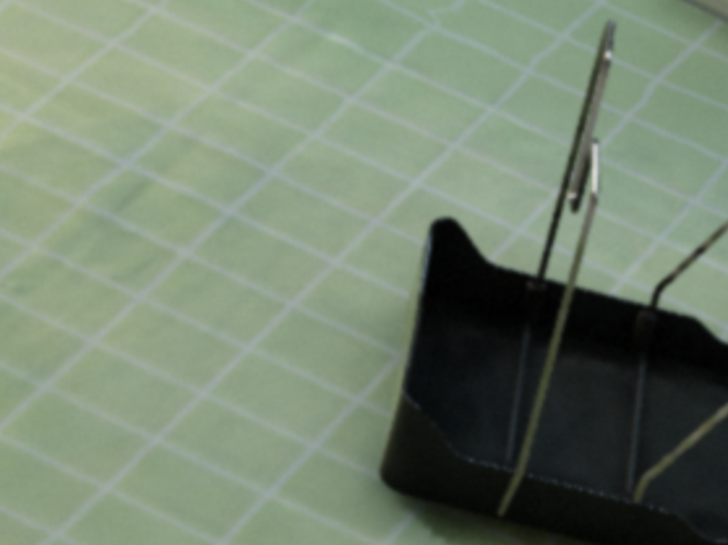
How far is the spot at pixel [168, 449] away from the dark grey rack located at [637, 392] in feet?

I get 0.7 ft.

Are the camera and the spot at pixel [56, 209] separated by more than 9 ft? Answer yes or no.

No.

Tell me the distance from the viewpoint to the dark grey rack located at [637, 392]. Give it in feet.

About 6.4 ft.

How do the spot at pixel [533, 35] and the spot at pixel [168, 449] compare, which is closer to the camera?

It looks like the spot at pixel [168, 449] is nearer.

